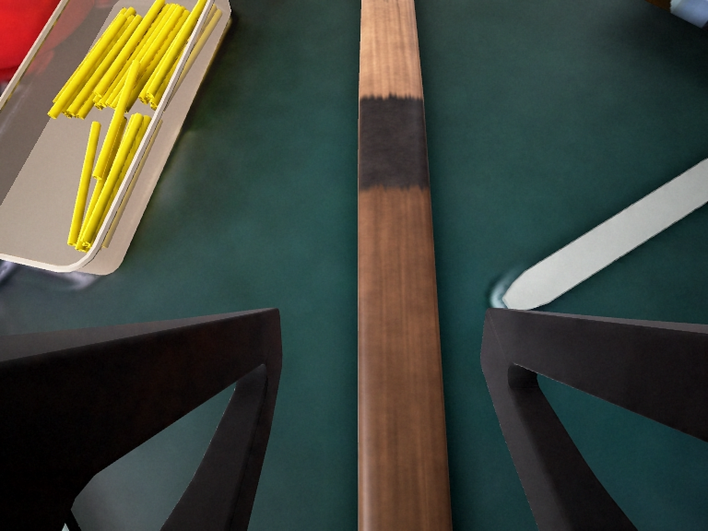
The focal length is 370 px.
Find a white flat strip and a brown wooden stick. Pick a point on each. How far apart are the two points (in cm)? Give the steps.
White flat strip: pixel (640, 228), depth ≈ 12.9 cm
Brown wooden stick: pixel (401, 384), depth ≈ 11.4 cm
Offset across the image ≈ 9.8 cm
Depth offset = 12.9 − 11.4 = 1.5 cm
Total distance = √(offset across the image² + depth offset²) = √(9.8² + 1.5²) = 9.9 cm
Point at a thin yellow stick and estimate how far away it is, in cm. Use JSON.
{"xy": [93, 140], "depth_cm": 16.4}
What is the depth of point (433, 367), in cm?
11.6
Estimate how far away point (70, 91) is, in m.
0.17
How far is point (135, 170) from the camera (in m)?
0.14
